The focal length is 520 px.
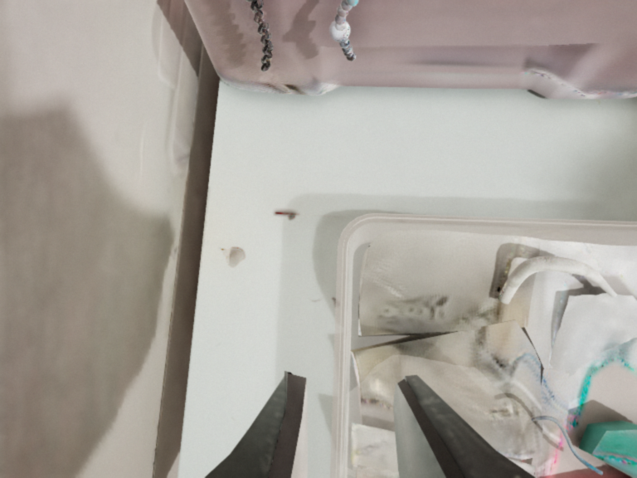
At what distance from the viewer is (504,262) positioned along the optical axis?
0.198 m

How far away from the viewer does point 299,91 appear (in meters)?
0.233

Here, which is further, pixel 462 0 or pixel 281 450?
pixel 462 0

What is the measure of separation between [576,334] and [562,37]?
0.109 m

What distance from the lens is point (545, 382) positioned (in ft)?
0.644

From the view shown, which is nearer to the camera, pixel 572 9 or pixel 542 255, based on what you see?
pixel 572 9

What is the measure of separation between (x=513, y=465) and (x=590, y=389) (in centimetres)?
16.0

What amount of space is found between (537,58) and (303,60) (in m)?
0.093

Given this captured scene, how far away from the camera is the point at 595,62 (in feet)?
0.661

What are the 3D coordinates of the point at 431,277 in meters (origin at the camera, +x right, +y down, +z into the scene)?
(0.042, 0.014, 0.196)

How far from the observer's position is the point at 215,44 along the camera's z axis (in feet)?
0.663

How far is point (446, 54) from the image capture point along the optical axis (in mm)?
208

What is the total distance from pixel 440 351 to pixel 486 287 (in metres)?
0.030

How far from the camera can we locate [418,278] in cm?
19.6

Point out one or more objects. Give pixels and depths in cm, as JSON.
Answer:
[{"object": "translucent packaging", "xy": [571, 313], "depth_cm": 19.6}, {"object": "beaded strand", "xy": [342, 30], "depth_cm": 16.1}, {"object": "dark grey chain", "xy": [268, 56], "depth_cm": 18.4}]

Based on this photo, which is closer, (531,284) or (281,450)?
(281,450)

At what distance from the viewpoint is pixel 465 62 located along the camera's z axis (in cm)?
21.3

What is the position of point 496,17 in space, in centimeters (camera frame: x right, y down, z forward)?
(5.8, -7.3, 17.2)
